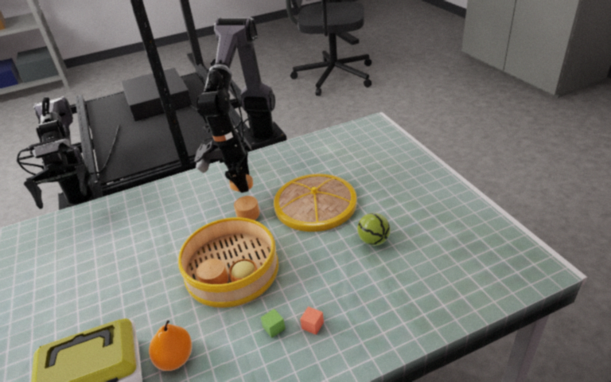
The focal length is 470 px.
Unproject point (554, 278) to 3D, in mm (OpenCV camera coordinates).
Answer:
(524, 185, 990)

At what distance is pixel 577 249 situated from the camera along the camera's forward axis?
2.026 m

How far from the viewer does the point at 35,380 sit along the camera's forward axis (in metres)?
0.821

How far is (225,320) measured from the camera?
98.4cm

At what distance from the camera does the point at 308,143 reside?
1.492m

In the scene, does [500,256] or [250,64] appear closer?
[500,256]

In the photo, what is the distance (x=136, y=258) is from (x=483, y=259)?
81.7 cm

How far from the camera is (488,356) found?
167.4cm

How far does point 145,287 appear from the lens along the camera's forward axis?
1076mm

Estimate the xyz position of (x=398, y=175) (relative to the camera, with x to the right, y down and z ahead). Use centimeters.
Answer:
(26.0, -4.3, 131.9)

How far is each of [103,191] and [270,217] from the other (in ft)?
1.999

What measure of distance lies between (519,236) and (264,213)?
2.047 feet

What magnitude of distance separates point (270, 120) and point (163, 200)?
43.0 centimetres

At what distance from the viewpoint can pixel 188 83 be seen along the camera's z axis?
2056 mm

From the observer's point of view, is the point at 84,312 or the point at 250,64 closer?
the point at 84,312

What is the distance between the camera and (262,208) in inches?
49.55

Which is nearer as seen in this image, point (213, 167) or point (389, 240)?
point (389, 240)
